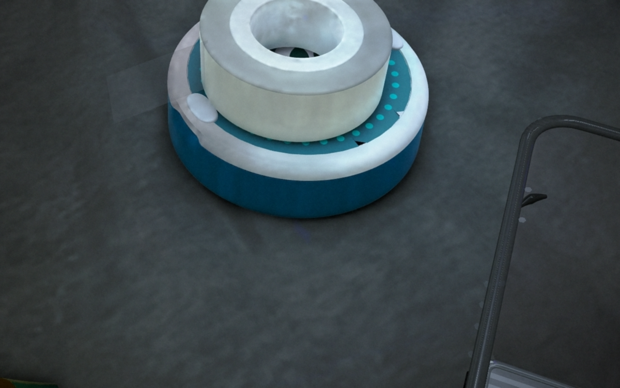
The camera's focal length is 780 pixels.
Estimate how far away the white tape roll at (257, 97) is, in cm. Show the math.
Physical size ≈ 6.9 cm
Edge pixels: (121, 71), (387, 71)
Size in the image = 387 - 121 = 266 px
Distance from the camera = focal length * physical size / size in the image = 780 * 6.9 / 266 = 20.2 cm
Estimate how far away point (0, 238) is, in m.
0.210
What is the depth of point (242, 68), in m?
0.201
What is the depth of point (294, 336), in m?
0.198
